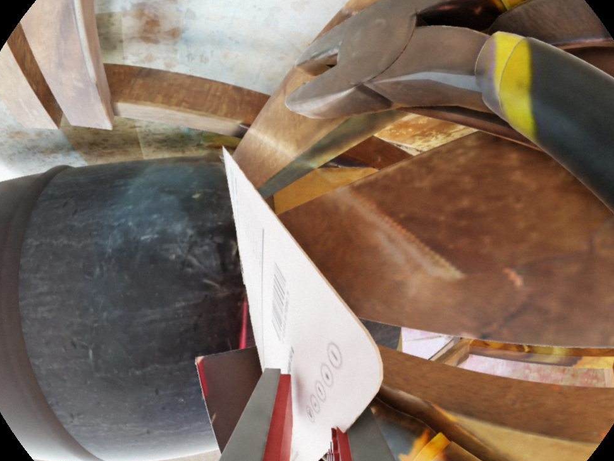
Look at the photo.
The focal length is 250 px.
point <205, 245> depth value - 10.1 inches
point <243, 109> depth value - 8.4 inches
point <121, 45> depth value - 6.8 inches
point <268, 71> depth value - 12.0 inches
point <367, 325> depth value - 12.9 inches
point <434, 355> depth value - 19.3 inches
